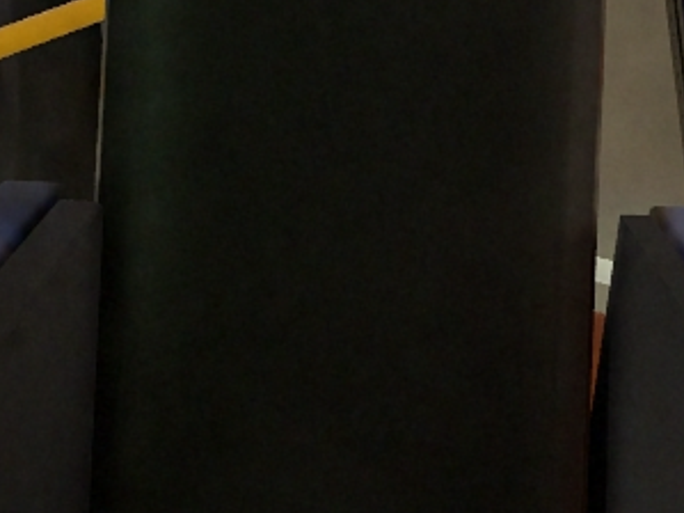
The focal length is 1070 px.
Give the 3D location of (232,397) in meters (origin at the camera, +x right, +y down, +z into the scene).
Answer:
(-0.007, 0.009, 0.069)

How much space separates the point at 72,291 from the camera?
6.3cm

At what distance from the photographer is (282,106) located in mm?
71

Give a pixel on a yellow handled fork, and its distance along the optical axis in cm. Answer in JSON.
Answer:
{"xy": [60, 17], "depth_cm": 16.4}

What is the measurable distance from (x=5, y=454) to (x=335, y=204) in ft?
0.090

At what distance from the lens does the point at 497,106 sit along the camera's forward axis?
70mm

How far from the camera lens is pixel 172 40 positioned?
7.1 cm

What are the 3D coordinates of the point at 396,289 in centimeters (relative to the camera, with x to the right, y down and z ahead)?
(0.4, 0.2, 6.9)

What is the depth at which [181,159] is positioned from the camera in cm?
7.0

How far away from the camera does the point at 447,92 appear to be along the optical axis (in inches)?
2.78

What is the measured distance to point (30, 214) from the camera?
0.217 ft

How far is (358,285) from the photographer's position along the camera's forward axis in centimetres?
6.9
